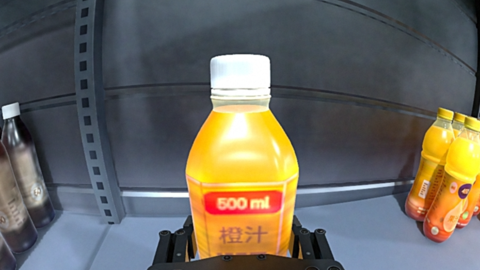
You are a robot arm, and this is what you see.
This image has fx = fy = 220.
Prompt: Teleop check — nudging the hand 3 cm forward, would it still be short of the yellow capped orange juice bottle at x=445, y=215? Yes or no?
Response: Yes.

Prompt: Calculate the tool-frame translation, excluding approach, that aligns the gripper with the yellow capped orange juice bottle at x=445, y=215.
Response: Right by 12.7 in; down by 2.0 in.

